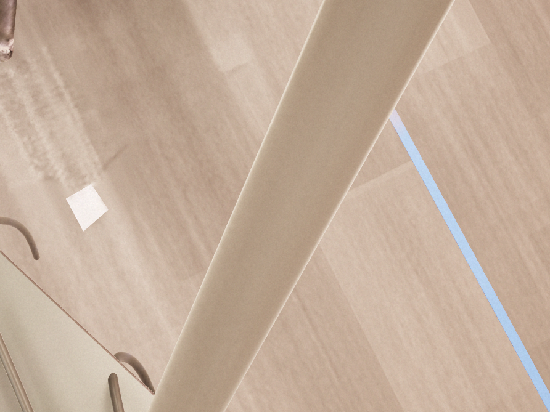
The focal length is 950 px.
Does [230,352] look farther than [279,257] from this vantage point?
Yes

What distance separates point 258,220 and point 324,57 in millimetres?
72

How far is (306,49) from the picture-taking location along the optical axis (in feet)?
0.990

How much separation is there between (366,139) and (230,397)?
0.511 feet

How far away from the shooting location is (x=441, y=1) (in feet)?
0.870

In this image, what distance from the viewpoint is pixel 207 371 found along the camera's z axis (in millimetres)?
393

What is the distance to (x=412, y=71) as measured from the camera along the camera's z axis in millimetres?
286

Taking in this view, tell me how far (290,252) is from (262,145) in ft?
0.129

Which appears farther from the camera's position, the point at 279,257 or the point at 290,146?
the point at 279,257

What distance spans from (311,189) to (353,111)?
1.40 inches

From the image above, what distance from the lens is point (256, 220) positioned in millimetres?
340

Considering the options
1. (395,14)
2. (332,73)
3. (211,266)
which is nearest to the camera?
(395,14)

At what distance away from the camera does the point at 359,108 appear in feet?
0.958

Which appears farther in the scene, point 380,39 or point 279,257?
point 279,257

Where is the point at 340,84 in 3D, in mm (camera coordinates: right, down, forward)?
(20, -37, 291)

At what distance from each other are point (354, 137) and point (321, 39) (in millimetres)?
32

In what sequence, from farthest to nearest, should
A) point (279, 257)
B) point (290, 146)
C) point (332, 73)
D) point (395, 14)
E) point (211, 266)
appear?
point (211, 266) > point (279, 257) > point (290, 146) > point (332, 73) > point (395, 14)

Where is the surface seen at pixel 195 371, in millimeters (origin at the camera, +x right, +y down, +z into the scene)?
(-33, 70, 398)

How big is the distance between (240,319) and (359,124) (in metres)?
0.107

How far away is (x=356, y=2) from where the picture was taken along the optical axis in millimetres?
276

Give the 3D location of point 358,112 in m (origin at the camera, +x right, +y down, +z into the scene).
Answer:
(0.026, -0.029, 0.293)

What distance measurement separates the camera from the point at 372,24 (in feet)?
0.902

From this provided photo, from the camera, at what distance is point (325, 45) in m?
0.290
